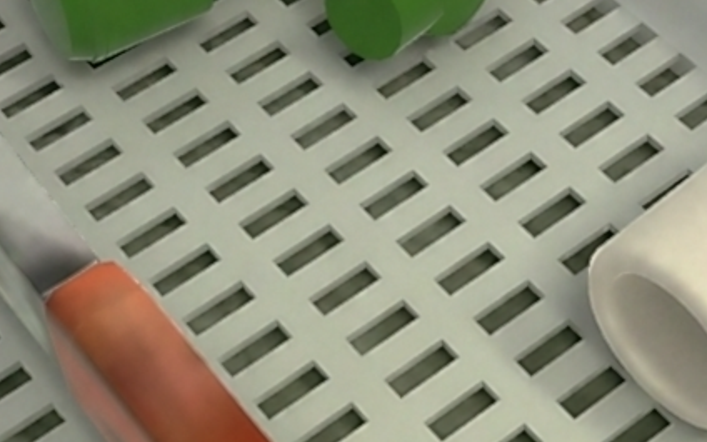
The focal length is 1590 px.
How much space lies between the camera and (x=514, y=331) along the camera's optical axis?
25.3 centimetres

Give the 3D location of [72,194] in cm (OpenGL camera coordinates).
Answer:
(-4.8, 0.5, -27.7)

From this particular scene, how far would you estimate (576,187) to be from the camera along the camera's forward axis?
270mm

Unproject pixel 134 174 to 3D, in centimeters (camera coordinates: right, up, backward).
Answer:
(-3.8, 0.8, -27.9)

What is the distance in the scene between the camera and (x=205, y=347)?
256 millimetres

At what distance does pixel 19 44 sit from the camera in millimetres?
299

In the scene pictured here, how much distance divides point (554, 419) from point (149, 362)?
70 millimetres

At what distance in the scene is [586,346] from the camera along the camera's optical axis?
251 mm

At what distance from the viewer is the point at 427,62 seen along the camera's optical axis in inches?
11.46

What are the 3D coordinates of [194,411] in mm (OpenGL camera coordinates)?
(-20, -24, -200)

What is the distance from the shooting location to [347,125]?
282 mm

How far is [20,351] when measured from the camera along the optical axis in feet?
0.85

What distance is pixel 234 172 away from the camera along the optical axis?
0.913ft
